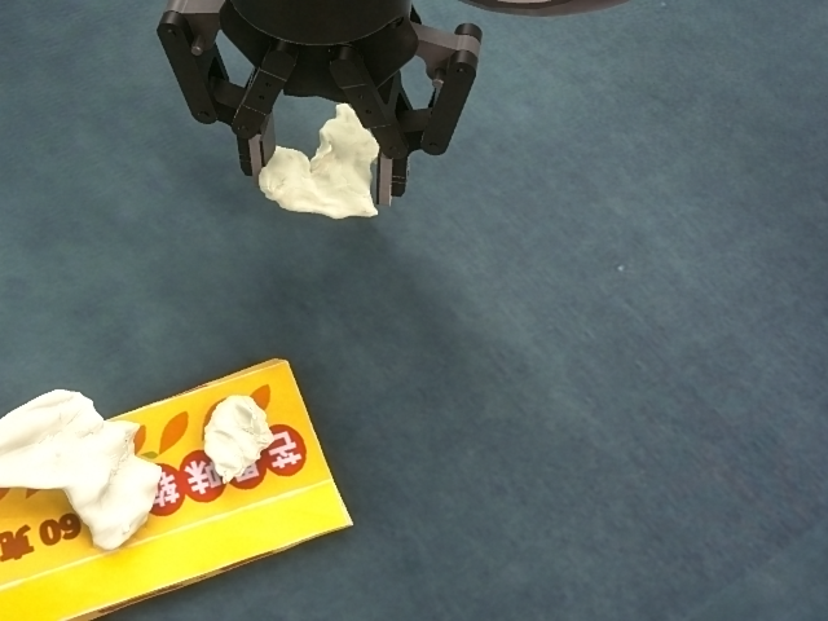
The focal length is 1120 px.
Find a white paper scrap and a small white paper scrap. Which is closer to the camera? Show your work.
White paper scrap: pixel (338, 153), depth ≈ 54.8 cm
Small white paper scrap: pixel (224, 436), depth ≈ 47.6 cm
Compare the depths: 47.6 < 54.8
Answer: small white paper scrap
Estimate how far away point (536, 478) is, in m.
0.513
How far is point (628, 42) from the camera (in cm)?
68.2
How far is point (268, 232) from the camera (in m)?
0.587
